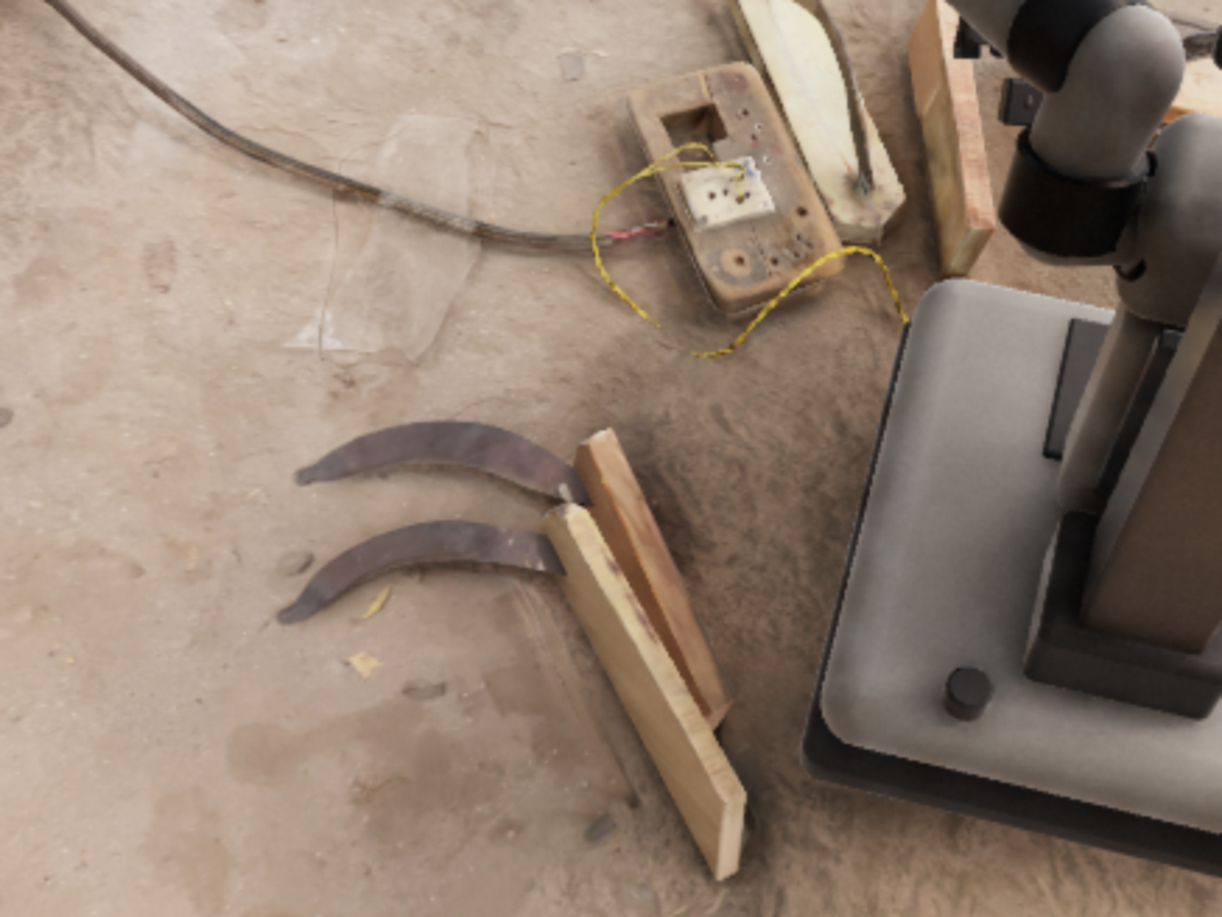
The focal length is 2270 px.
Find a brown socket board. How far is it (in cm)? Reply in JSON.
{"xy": [781, 208], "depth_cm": 229.8}
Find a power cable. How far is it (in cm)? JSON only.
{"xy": [127, 62], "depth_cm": 240.5}
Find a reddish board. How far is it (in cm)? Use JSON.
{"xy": [946, 183], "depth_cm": 229.4}
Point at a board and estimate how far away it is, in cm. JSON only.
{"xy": [686, 745], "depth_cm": 202.6}
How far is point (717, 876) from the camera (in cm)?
204.7
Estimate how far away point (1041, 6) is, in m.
1.57
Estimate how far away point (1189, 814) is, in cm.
189.9
